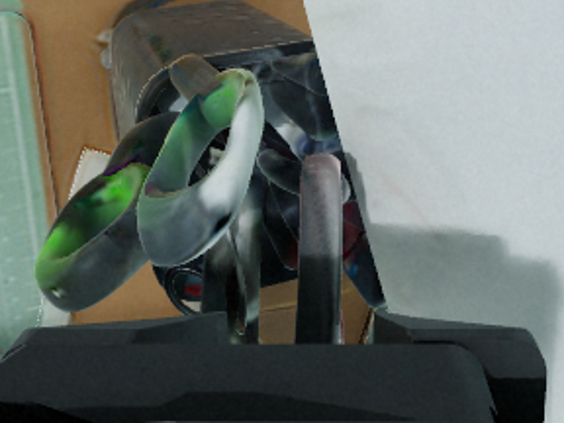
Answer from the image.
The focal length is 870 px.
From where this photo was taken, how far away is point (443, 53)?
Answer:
22.9cm
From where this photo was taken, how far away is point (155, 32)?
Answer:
31.3cm
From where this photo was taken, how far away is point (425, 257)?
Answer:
28.2cm
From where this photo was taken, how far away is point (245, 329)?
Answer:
29.1cm
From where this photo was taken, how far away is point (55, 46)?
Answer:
35.2cm
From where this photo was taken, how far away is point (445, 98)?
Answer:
23.7cm
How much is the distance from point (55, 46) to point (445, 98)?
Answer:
18.0cm
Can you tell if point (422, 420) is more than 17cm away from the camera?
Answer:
no
